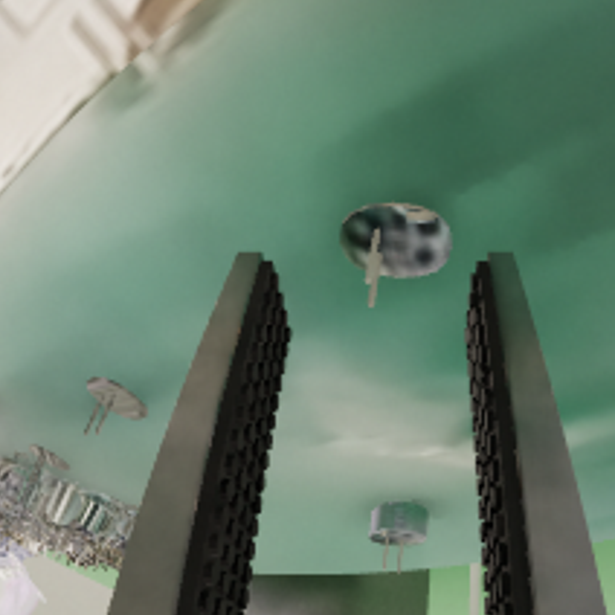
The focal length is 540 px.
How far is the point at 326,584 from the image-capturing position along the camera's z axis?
444 millimetres

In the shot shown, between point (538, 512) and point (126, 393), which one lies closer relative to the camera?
point (538, 512)

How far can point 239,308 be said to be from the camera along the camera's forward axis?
87 millimetres

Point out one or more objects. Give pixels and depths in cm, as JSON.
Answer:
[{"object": "mottled grey disc", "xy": [393, 230], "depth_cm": 11.0}]

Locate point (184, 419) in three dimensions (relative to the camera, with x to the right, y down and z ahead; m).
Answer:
(-0.017, 0.016, 0.074)

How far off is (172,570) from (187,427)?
2.0 centimetres

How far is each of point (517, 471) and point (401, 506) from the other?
16.6 centimetres

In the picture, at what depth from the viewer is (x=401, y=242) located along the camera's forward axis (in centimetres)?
11.2

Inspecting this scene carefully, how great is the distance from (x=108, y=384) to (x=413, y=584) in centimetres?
42.4

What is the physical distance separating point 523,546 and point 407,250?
7.1 centimetres

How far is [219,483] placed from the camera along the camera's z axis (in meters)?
0.069

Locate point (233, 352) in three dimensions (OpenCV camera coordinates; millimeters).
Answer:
(-11, 7, 82)

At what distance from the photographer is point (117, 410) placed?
8.08 inches

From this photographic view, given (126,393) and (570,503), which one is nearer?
(570,503)

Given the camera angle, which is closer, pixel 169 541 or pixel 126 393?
pixel 169 541

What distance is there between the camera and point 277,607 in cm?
45.7

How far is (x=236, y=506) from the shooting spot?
0.236ft

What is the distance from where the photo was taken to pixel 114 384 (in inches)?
7.47
